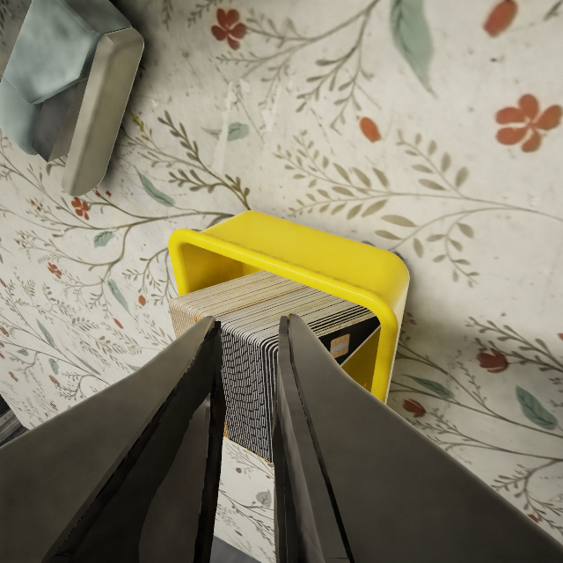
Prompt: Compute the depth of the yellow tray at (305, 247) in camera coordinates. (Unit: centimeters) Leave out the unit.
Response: 18.2

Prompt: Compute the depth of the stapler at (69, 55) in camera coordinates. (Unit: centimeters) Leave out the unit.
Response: 18.7

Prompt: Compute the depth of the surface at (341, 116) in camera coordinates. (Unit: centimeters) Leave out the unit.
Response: 16.7

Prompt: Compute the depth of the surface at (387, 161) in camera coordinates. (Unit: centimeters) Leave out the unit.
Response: 16.7

